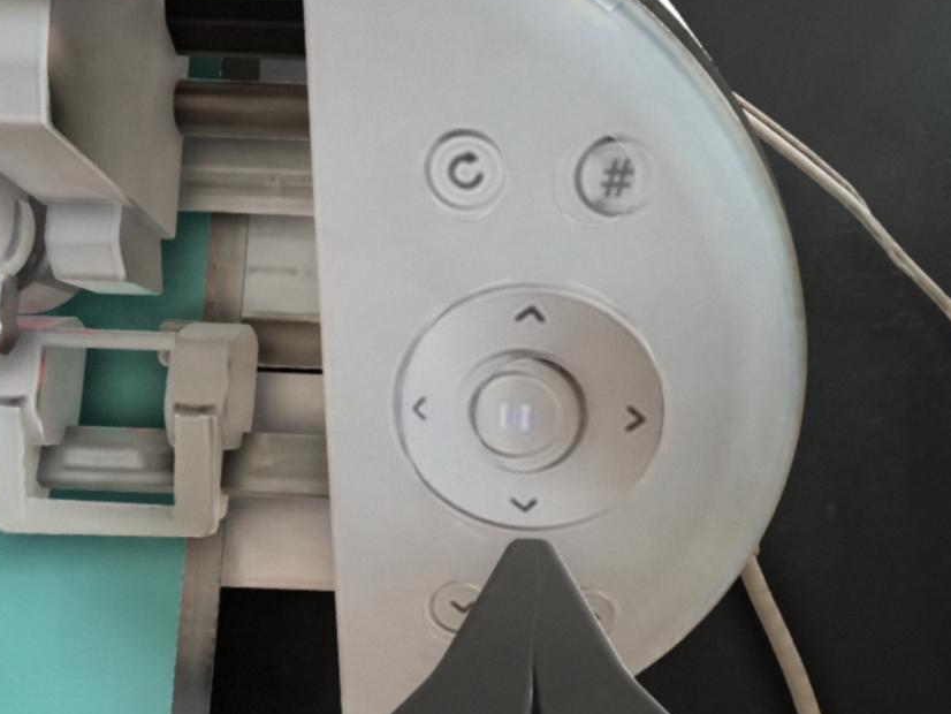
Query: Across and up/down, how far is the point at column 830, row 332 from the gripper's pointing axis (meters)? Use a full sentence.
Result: Aligning the claw with the point at column 830, row 332 in the gripper frame takes 0.068 metres to the right and 0.031 metres down.
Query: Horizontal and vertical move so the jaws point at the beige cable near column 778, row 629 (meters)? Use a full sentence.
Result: To line the gripper up with the beige cable near column 778, row 629, it should move 0.052 metres to the right and 0.075 metres down.
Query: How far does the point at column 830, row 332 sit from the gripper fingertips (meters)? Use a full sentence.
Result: The distance separating the point at column 830, row 332 from the fingertips is 0.140 metres.
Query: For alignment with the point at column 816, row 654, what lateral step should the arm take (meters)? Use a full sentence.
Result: Compared with the fingertips, the point at column 816, row 654 sits off to the side by 0.063 metres to the right.
